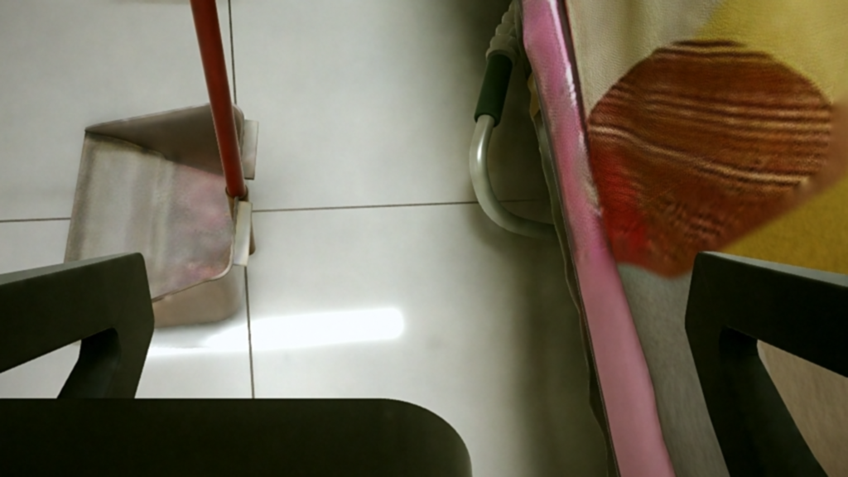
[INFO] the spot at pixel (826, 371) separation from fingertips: 39.3 cm
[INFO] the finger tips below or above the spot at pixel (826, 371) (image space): above
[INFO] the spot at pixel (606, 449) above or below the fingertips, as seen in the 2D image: below
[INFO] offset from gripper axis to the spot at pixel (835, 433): 22.8 cm to the right and 22.3 cm down
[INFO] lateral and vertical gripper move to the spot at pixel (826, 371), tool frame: 22.7 cm to the right and 19.6 cm down
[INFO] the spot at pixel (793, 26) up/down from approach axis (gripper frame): 2.6 cm down
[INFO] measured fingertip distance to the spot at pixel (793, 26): 42.8 cm
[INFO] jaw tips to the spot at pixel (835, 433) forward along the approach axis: 23.3 cm
